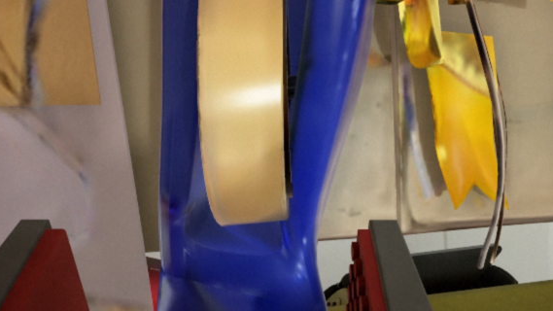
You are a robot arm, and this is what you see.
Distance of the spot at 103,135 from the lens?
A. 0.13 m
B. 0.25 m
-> B. 0.25 m
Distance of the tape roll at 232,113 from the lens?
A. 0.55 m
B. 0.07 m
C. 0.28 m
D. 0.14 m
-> D. 0.14 m
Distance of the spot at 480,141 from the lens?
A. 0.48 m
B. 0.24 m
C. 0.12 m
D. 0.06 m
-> B. 0.24 m
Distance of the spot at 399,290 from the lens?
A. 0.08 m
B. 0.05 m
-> A. 0.08 m
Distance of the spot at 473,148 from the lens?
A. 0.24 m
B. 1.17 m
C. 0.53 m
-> A. 0.24 m
